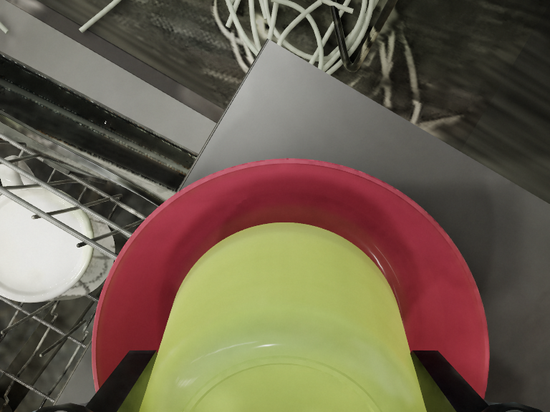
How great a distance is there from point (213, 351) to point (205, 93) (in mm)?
1013

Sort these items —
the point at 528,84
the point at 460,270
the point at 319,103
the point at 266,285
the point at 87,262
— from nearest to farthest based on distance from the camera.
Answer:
1. the point at 266,285
2. the point at 460,270
3. the point at 319,103
4. the point at 87,262
5. the point at 528,84

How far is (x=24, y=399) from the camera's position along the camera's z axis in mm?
781

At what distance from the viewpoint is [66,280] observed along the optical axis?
1.325 ft

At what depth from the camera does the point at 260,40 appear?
42.44 inches

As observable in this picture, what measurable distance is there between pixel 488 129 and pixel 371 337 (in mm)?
1050

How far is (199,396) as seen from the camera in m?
0.107

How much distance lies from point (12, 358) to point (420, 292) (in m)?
0.680

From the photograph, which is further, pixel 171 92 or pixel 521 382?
pixel 171 92

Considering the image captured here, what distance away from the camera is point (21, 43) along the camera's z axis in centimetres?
108.8

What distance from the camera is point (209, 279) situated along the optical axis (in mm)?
150

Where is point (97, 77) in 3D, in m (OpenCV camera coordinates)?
(-0.327, -0.237, 1.089)

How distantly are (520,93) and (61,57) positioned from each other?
84.5cm

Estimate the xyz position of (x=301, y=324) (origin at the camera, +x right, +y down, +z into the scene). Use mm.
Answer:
(5, 22, 109)

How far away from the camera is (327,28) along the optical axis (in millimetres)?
1074

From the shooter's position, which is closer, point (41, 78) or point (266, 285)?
point (266, 285)

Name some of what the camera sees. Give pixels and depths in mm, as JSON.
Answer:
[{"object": "dishwasher rack", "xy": [46, 342], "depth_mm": 564}]

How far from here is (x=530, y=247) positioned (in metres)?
0.231
